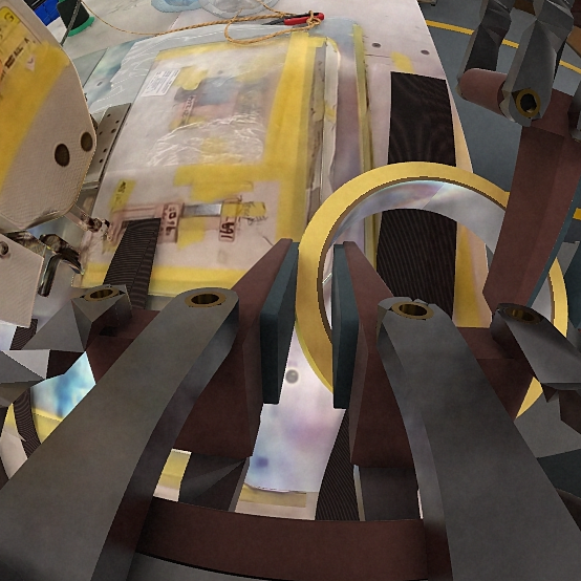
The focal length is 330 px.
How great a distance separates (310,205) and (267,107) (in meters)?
0.133

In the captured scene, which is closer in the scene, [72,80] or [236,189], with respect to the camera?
[72,80]

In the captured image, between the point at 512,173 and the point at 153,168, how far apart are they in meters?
1.466

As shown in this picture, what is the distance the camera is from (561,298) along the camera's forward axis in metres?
0.089

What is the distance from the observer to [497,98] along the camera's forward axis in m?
0.050

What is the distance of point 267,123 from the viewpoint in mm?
312

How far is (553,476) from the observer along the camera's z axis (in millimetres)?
843

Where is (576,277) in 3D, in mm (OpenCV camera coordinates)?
(103, -6, 89)

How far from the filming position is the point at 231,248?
277 millimetres

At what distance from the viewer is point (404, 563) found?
1.6 centimetres

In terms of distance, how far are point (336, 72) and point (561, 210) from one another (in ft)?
1.193

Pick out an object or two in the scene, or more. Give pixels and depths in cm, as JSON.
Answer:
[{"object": "yellow tape roll", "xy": [417, 178], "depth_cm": 10.3}, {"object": "dark brown strap", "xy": [450, 300], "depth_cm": 25.9}]

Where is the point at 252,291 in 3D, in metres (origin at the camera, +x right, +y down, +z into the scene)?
(-0.007, 0.000, 0.063)

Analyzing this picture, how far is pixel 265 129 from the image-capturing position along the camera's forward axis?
1.017 feet

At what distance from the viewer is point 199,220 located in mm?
286

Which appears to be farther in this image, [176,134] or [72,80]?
[176,134]

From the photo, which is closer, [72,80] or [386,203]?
[386,203]

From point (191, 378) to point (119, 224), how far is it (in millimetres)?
317
